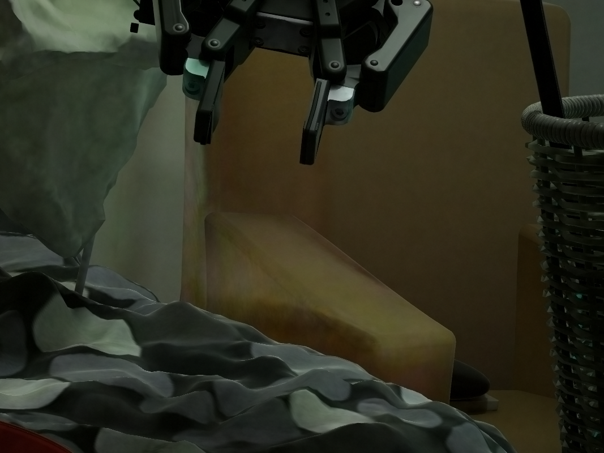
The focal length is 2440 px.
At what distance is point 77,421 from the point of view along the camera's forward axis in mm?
1325

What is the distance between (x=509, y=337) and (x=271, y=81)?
456 mm

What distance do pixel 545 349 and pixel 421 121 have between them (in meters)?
0.321

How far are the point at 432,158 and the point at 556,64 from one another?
215 mm

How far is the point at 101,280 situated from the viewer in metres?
1.761

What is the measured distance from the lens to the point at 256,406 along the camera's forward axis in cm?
138.0

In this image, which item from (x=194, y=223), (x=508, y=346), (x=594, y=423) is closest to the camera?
(x=594, y=423)

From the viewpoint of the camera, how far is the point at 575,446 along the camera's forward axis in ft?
2.945

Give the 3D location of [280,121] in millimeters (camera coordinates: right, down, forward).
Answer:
(-25, -121, 2818)

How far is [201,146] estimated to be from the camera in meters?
2.786

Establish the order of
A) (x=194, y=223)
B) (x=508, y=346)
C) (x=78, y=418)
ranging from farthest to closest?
1. (x=508, y=346)
2. (x=194, y=223)
3. (x=78, y=418)

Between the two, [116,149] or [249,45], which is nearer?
[249,45]

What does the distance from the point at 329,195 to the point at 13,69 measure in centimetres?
149.1

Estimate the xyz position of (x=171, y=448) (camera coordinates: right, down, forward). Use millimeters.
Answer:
(-69, 116, 1278)

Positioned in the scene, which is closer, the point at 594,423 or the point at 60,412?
the point at 594,423

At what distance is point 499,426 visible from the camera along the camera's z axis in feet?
9.198

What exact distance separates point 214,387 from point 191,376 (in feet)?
0.144

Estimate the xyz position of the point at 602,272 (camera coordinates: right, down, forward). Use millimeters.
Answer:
(105, 16, 850)

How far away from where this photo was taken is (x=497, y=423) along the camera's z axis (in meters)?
2.815

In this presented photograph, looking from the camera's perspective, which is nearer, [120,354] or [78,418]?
[78,418]

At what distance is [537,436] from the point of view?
9.135 ft

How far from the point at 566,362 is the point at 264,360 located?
61.9 centimetres

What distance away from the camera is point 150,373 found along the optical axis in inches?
56.98
